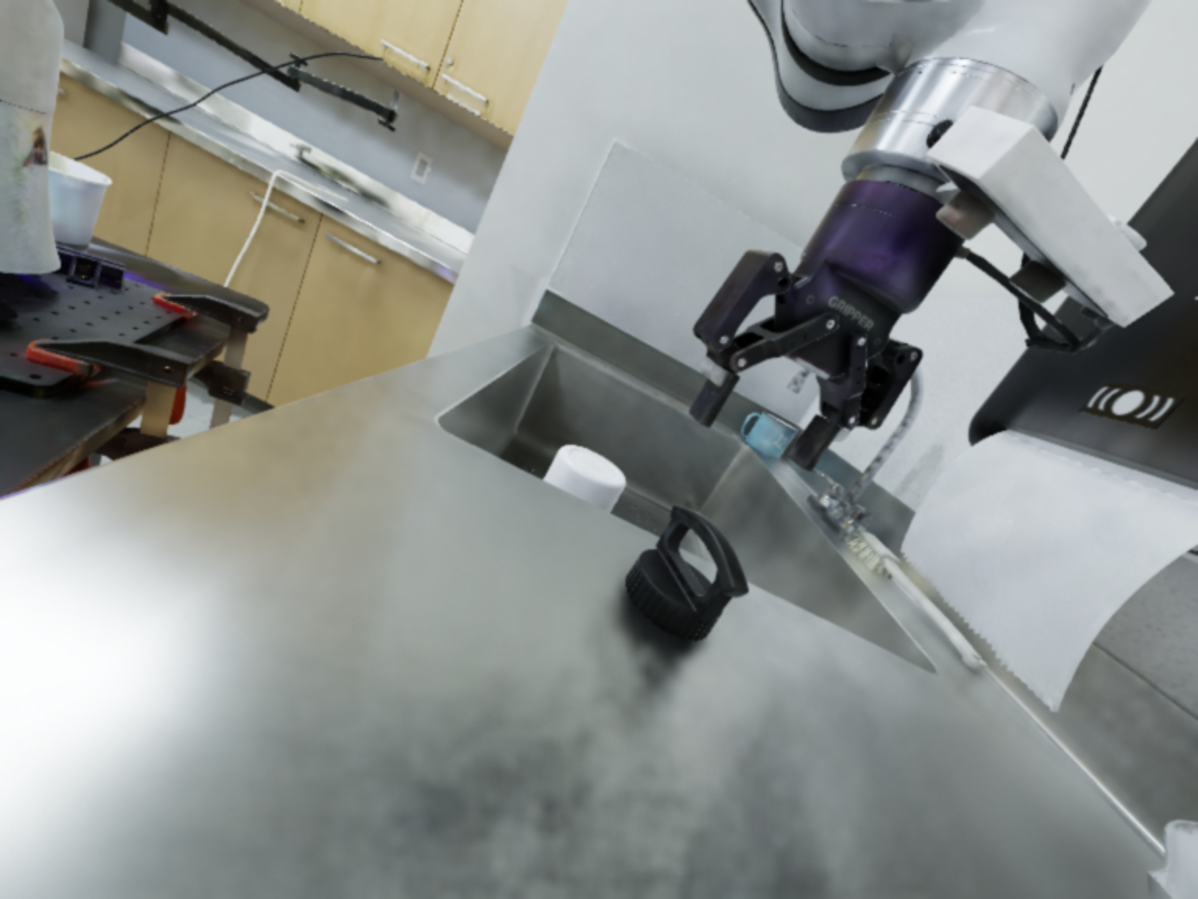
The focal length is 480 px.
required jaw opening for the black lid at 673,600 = 74 millimeters
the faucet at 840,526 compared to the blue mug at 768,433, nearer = The faucet
